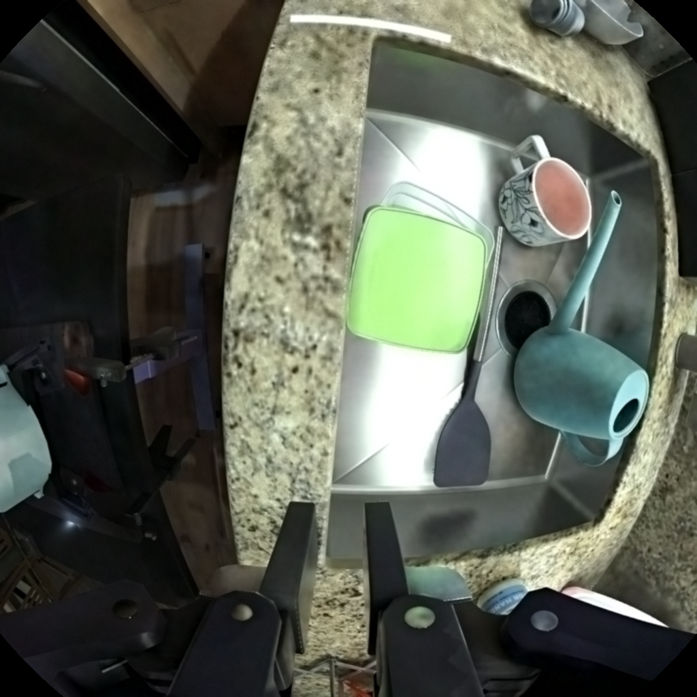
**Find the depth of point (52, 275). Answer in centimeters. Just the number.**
24.0

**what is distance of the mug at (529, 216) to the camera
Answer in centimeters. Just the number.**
29.1

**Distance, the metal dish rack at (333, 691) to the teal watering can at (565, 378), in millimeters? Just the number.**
511

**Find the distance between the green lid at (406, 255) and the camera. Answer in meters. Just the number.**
0.230

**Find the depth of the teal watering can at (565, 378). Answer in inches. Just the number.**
11.5

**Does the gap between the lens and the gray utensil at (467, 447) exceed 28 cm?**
yes

